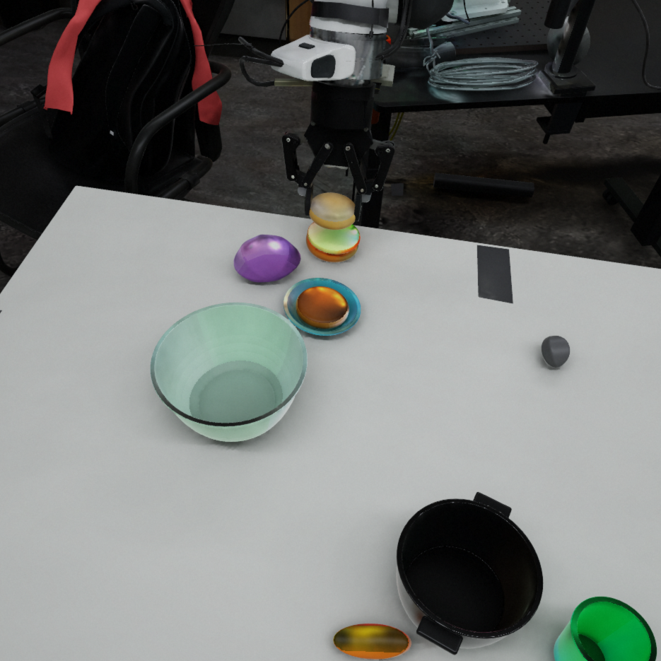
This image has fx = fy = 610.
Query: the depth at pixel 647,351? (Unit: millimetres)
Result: 781 millimetres
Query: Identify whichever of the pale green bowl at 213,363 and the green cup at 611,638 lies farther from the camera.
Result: The pale green bowl
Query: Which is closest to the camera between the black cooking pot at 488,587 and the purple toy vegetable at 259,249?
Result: The black cooking pot
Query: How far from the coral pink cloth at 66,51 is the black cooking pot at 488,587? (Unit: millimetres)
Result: 1434 millimetres
